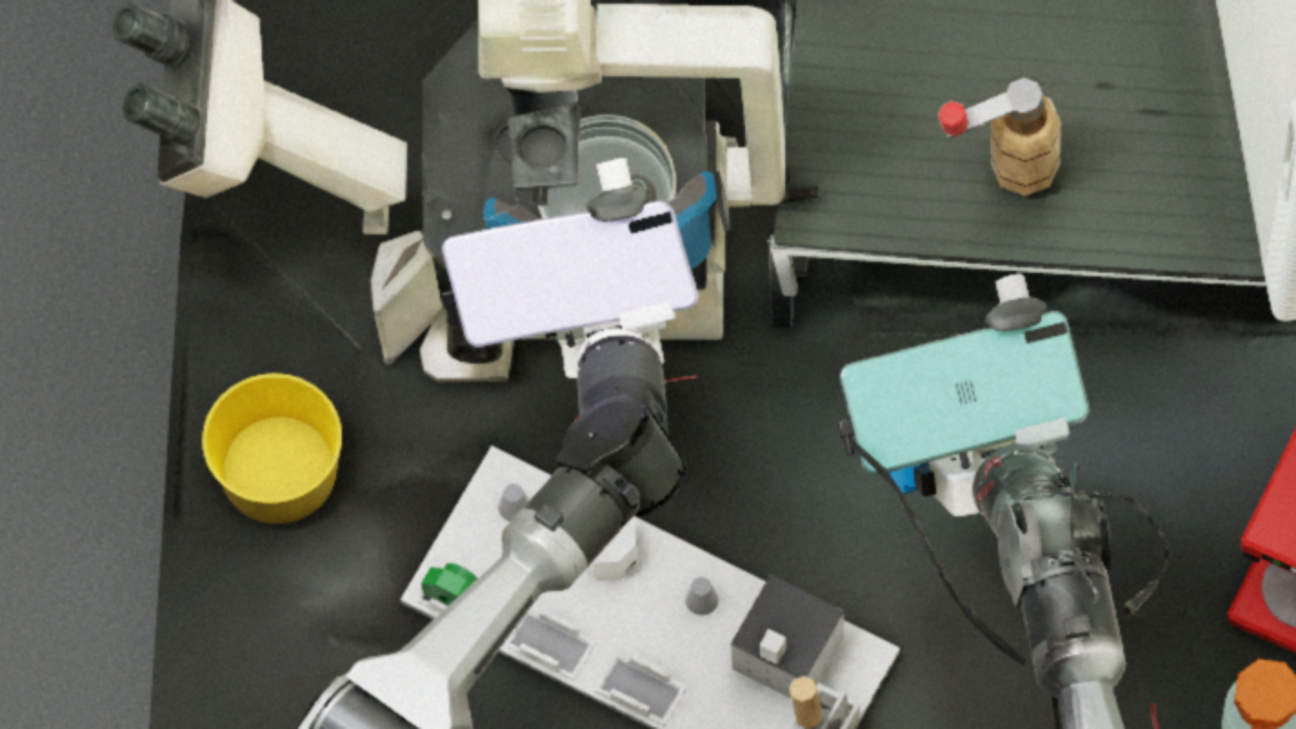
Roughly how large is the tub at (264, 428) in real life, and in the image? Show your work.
Physical span ≈ 10.5 cm
Edges: (271, 374), (271, 523)
Apparent span = 523 − 374 = 149 px
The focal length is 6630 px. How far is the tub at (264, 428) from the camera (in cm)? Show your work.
Distance = focal length × physical span ÷ apparent span = 6630 × 10.5 ÷ 149 = 467.2 cm
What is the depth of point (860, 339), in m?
4.728
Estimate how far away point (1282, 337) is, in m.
4.713
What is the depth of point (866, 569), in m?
4.659
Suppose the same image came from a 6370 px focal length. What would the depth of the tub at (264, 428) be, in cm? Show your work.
Distance = focal length × physical span ÷ apparent span = 6370 × 10.5 ÷ 149 = 448.9 cm
